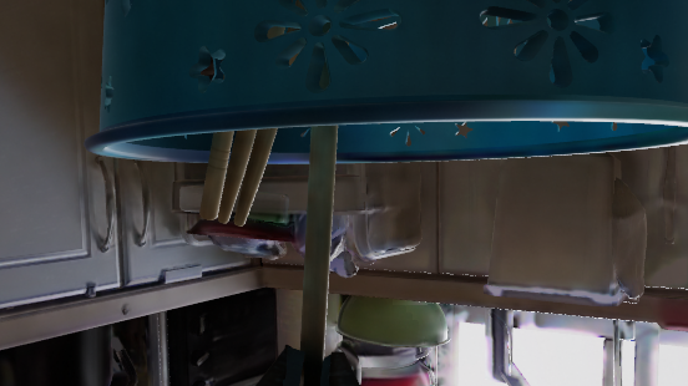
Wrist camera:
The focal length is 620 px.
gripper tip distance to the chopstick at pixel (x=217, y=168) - 66 millimeters
